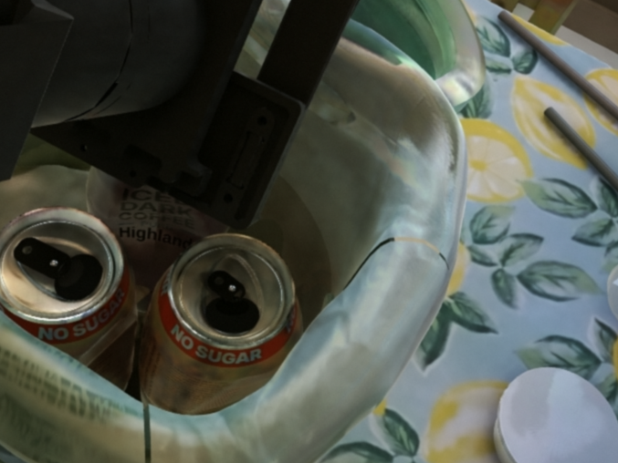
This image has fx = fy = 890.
In this image, which is closer: the spot at pixel <350, 160> or the small tub at <529, 426>?
The spot at pixel <350, 160>.
Has the spot at pixel <272, 332> got more than 63 cm of space between it and the camera? True or false?
False.
I need to know which is nearer the camera, the straw at <578, 142> or the spot at pixel <250, 159>.
The spot at pixel <250, 159>.
how much deeper in the frame is the spot at pixel <481, 169> than the spot at pixel <57, 406>
Give it in cm.
About 35.5 cm.
